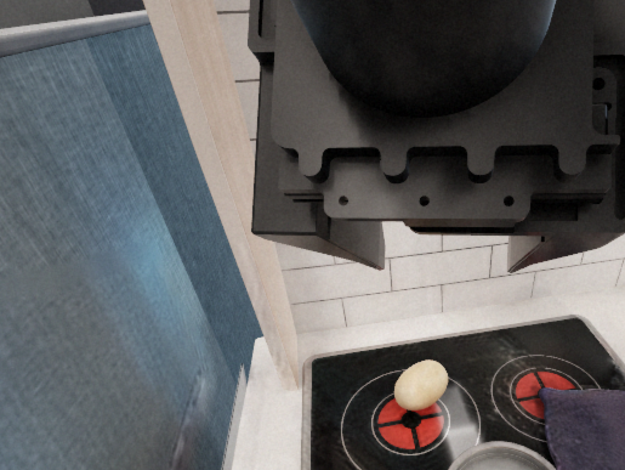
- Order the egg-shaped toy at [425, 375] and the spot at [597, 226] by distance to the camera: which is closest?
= spot at [597, 226]
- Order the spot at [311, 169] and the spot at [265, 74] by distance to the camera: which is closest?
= spot at [311, 169]
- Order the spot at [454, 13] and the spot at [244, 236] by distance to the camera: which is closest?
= spot at [454, 13]
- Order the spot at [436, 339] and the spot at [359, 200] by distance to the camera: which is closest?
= spot at [359, 200]
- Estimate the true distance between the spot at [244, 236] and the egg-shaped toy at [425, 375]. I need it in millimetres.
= 155
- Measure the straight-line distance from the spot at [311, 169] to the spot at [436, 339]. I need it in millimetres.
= 298
